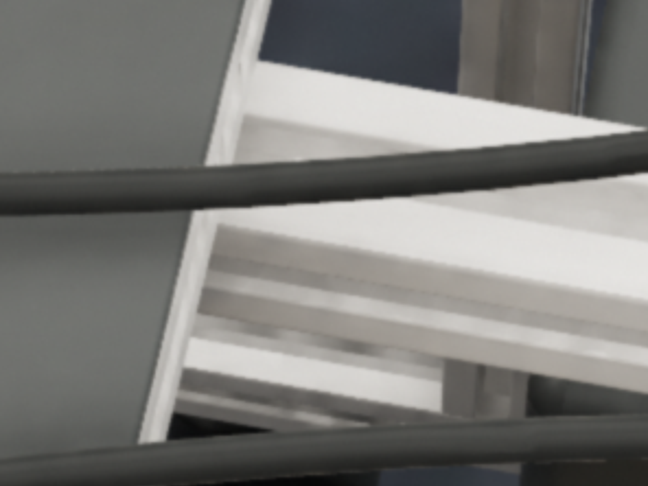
Of the surface at (576,22) and the surface at (191,276), the shallower in depth is the surface at (191,276).
The distance between the lens and the surface at (276,9) is 1254 mm.
The surface at (180,33) appears at a camera distance of 574 mm.
The camera sees the surface at (123,471) at a depth of 523 mm.
